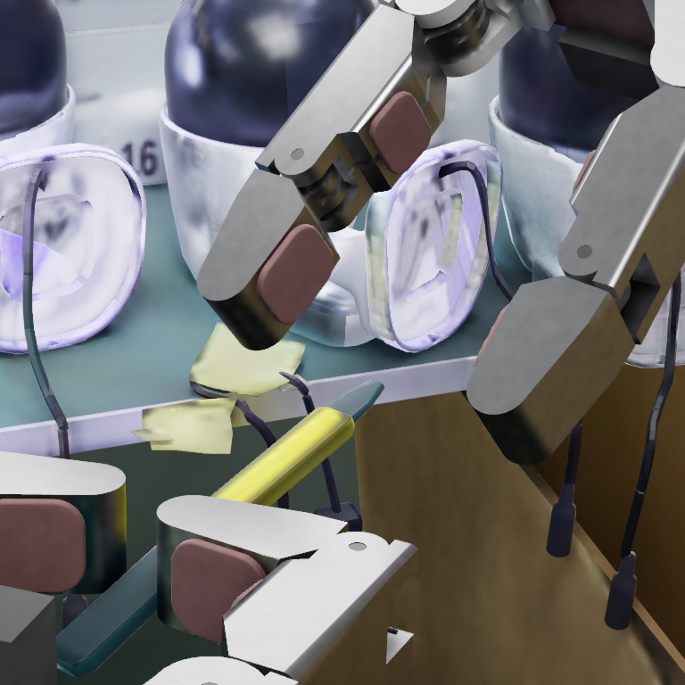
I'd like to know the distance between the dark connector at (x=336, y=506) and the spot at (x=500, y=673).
10.1 inches
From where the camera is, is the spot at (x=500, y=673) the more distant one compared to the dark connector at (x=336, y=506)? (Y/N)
Y
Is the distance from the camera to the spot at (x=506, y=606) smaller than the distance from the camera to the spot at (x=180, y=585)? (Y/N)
N
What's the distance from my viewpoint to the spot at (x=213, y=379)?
33.9 inches
